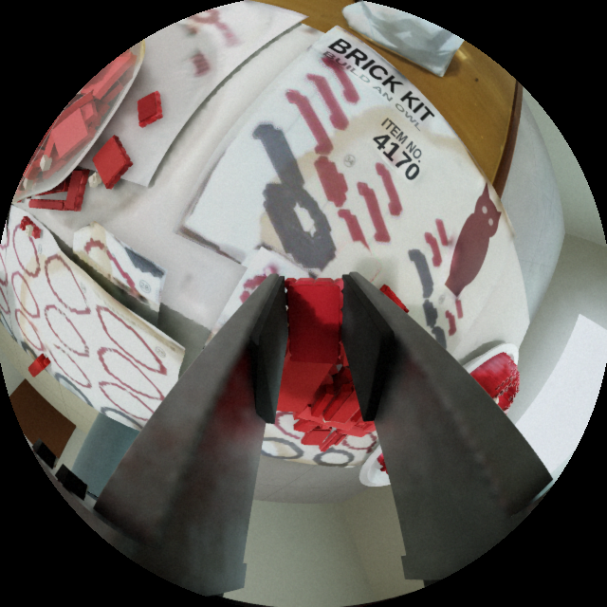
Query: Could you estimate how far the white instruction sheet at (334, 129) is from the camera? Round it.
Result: 10 cm
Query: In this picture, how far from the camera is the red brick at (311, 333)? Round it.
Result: 9 cm
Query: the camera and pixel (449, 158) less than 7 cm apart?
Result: No
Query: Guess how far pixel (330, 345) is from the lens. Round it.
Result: 9 cm
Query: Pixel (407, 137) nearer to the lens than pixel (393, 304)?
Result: No
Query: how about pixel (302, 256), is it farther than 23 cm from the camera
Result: No
